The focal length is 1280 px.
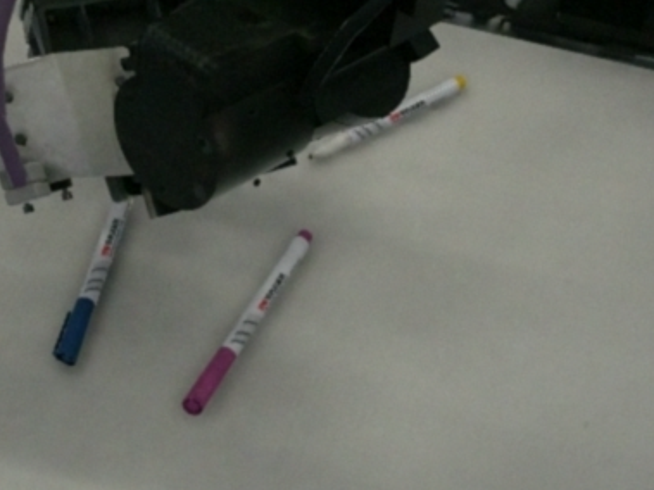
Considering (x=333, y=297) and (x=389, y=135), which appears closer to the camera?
(x=333, y=297)

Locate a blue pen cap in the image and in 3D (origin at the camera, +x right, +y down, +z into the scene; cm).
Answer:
(76, 328), at (-13.6, 4.5, 70.1)

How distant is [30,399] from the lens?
0.68m

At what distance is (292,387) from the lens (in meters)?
0.70

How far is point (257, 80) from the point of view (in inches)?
18.82

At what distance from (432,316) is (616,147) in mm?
199

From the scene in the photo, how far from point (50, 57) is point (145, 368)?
0.22 m

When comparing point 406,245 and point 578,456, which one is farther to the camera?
point 406,245

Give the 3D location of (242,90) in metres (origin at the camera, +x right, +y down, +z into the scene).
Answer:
(-0.031, -0.057, 0.474)

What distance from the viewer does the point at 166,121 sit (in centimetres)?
47.8

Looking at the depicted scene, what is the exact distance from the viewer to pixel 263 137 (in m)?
0.48

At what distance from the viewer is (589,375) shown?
0.71 metres

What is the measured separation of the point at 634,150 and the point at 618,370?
0.19 m

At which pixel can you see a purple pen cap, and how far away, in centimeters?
[204,383], 67.7 centimeters

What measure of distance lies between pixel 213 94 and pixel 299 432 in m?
0.27

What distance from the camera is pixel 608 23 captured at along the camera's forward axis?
89.0cm

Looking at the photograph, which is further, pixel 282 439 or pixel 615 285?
pixel 615 285

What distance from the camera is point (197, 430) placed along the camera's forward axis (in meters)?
0.68

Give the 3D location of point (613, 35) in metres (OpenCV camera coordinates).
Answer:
(0.201, -0.147, 0.895)
